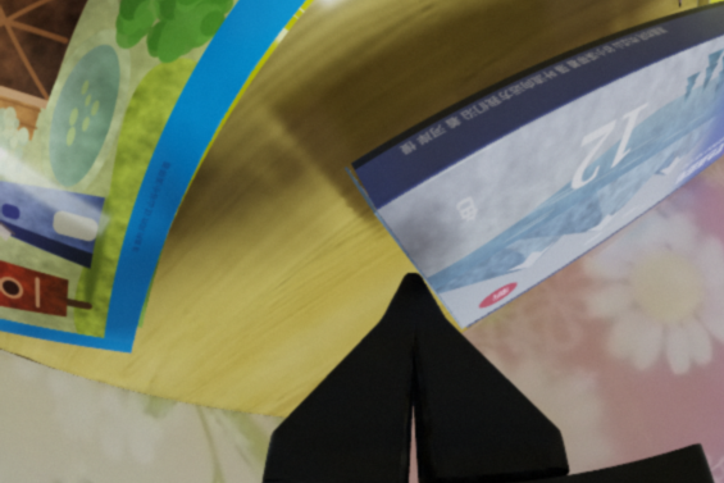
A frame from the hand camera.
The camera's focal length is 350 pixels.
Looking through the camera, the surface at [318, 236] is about 18.9 cm away.
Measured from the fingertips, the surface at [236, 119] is 9.6 cm away.
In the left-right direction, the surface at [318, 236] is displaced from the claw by 5.1 cm left.
